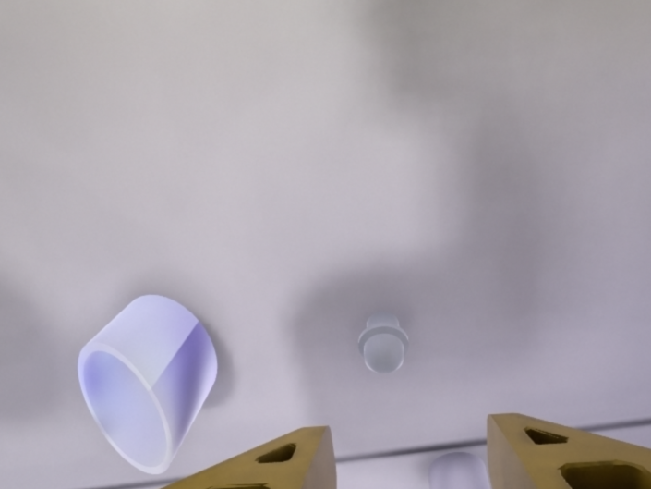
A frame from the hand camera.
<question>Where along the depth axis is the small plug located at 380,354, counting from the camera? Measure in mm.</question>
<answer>approx. 101 mm</answer>
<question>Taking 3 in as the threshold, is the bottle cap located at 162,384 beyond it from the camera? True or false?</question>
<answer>true</answer>
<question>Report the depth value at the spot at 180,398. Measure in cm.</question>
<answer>approx. 10.6 cm</answer>
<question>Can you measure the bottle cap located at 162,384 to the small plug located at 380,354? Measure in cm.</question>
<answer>approx. 4.3 cm</answer>
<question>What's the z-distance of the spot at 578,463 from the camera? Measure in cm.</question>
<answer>approx. 6.5 cm</answer>
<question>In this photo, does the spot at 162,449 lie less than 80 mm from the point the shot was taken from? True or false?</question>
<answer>false</answer>
